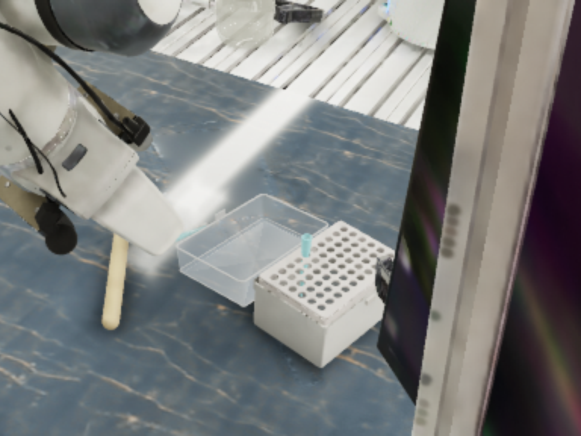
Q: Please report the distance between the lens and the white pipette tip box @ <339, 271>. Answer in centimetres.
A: ~80.2cm
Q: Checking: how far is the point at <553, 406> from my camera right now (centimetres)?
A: ~40.1cm
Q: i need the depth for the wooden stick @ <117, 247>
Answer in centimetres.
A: ~87.7cm
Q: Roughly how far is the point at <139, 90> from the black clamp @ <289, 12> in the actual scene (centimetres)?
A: ~22.6cm
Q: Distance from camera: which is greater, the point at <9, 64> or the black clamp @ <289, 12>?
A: The black clamp @ <289, 12>
